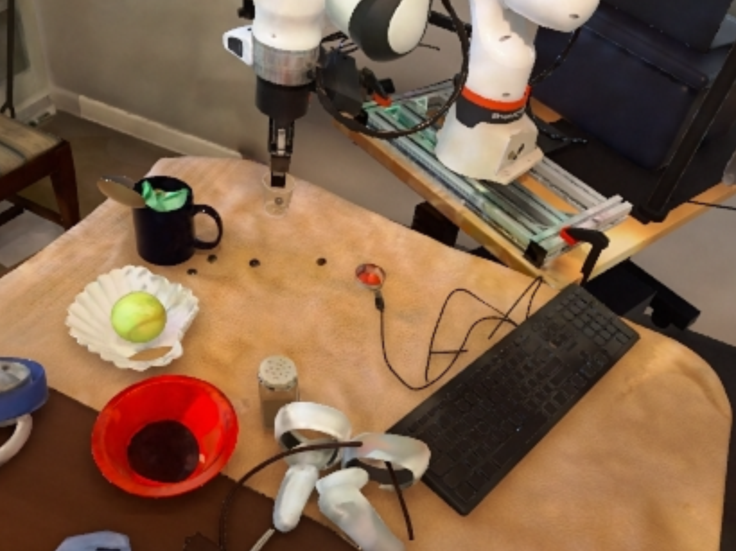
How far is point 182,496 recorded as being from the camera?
2.325 feet

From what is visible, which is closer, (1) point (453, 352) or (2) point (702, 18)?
(1) point (453, 352)

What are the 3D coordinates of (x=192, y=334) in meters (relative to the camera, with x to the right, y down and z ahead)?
(-0.224, 0.078, 0.870)

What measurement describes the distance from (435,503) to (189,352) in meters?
0.357

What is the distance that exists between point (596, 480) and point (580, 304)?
29.9cm

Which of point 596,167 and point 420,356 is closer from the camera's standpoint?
point 420,356

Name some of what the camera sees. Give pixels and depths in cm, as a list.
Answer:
- white controller [349,512]: 67.1 cm
- red bowl [160,454]: 73.1 cm
- black keyboard [499,410]: 82.4 cm

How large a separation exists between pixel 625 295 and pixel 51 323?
1.590 meters

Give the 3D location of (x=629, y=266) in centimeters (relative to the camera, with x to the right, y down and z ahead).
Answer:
(87.7, -2.8, 220.8)

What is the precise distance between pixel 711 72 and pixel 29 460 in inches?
49.85

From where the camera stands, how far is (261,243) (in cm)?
102.0

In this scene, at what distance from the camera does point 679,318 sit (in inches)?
81.70

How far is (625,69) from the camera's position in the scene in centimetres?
136.2

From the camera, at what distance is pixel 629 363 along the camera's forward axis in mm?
939

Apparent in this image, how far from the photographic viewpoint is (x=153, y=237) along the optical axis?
92.0 cm

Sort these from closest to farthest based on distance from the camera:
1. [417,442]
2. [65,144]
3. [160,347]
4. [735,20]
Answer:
[417,442]
[160,347]
[735,20]
[65,144]

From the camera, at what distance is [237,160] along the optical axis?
3.830 feet

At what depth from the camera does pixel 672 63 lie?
1264 mm
